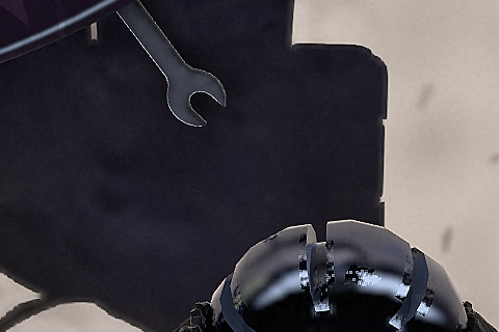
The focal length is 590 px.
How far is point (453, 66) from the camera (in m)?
0.159
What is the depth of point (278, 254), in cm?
8.0
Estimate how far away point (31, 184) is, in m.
0.185
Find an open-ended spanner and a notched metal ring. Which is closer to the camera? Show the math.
Open-ended spanner: at (185, 75), depth ≈ 16.1 cm
Notched metal ring: at (259, 301), depth ≈ 7.8 cm
Compare the depths: 7.8 < 16.1
Closer: notched metal ring
